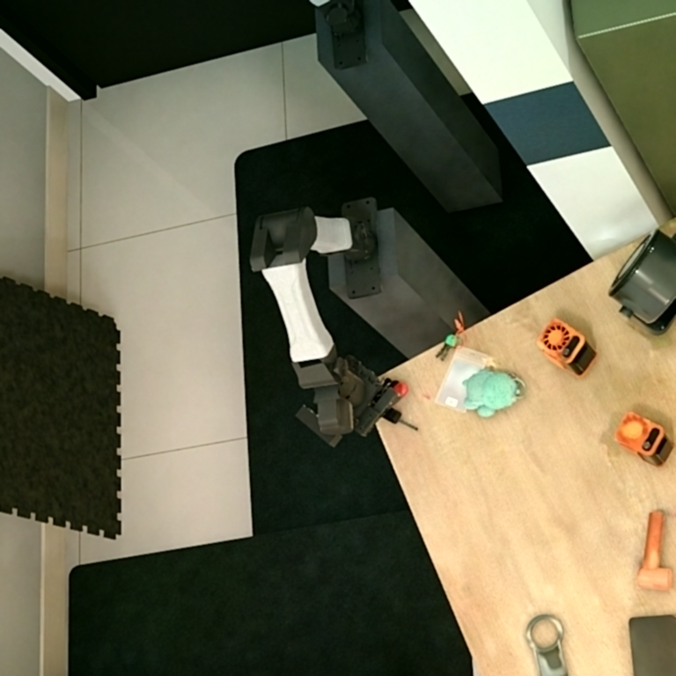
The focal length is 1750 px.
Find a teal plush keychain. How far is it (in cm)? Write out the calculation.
Position in the image: (482, 391)
Edges: (463, 402), (518, 374)
Span in the image = √((518 - 463)² + (402 - 374)²) = 62 px
Real span ≈ 11.3 cm
Distance = focal length · real span / span in the image = 1750 · 11.3 / 62 = 319.0 cm
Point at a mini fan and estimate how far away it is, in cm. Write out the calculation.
Position in the image: (562, 350)
Edges: (543, 331), (591, 364)
Span in the image = √((591 - 543)² + (364 - 331)²) = 58 px
Real span ≈ 10.9 cm
Distance = focal length · real span / span in the image = 1750 · 10.9 / 58 = 328.9 cm
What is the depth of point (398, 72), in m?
3.598
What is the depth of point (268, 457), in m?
4.224
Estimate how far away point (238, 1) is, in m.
4.409
